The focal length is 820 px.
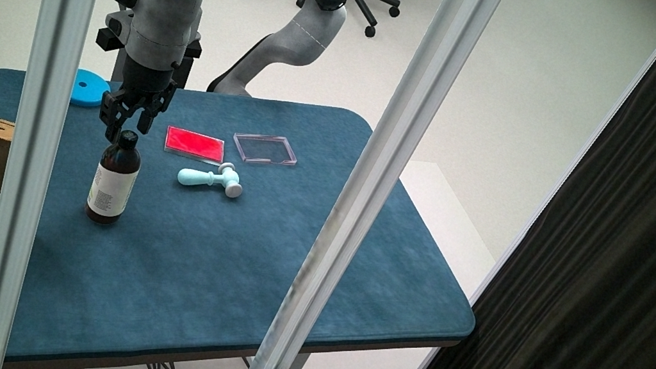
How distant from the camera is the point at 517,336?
149.9 cm

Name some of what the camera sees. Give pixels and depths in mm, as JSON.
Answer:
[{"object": "dark bottle", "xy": [118, 182], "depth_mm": 1385}, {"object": "red flat case", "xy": [205, 150], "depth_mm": 1710}, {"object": "toy hammer", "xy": [232, 184], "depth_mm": 1621}]

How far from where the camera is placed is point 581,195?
1.437 m

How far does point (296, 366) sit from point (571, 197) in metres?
0.914

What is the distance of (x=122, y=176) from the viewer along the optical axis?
137.7cm

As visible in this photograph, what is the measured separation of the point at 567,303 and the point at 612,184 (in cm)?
21.3

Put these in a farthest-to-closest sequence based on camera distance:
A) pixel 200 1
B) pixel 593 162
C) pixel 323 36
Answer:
1. pixel 323 36
2. pixel 593 162
3. pixel 200 1

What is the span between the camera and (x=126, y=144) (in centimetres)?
135.6

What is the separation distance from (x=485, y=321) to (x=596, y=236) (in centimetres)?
35.9

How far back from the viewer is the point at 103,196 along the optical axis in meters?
1.406

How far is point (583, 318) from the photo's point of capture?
1326 mm

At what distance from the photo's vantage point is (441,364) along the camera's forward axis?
1.776 meters

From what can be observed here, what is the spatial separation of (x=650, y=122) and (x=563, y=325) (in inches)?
14.14

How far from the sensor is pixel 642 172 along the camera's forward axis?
1.295 m

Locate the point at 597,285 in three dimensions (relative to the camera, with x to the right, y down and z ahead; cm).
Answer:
(43.0, 16.1, 131.2)

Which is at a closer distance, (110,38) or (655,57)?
(110,38)

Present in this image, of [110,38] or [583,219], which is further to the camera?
[583,219]

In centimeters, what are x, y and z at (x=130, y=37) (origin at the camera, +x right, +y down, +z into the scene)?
(-29.5, -21.9, 122.8)
